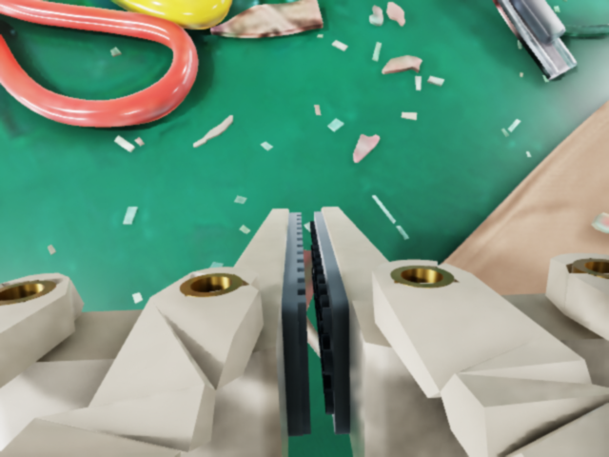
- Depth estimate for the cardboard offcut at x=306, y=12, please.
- 18.0 centimeters.
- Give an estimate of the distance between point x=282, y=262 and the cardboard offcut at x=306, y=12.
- 15.5 centimeters.
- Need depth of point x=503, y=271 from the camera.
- 14.9 centimeters.
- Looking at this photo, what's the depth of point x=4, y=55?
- 16.8 centimeters.
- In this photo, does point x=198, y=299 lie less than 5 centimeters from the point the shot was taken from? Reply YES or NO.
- YES.
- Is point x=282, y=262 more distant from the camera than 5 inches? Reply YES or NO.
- NO.
